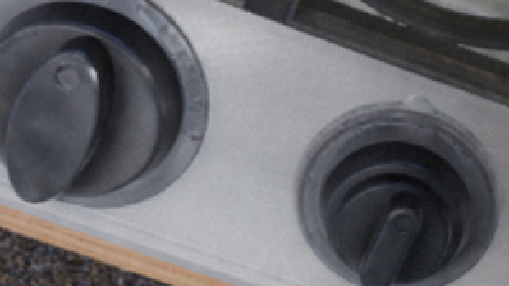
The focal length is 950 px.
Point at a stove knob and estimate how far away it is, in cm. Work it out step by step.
Pixel: (63, 87)
Edges: (32, 8), (121, 187)
Size in the image = √((121 − 32)² + (187 − 8)²) = 200 px
True size ≈ 4.5 cm
Distance = focal length × true size ÷ size in the image = 950 × 4.5 ÷ 200 = 21.4 cm
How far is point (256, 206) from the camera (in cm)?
23.5
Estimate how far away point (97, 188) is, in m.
0.22
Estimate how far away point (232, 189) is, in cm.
23.4
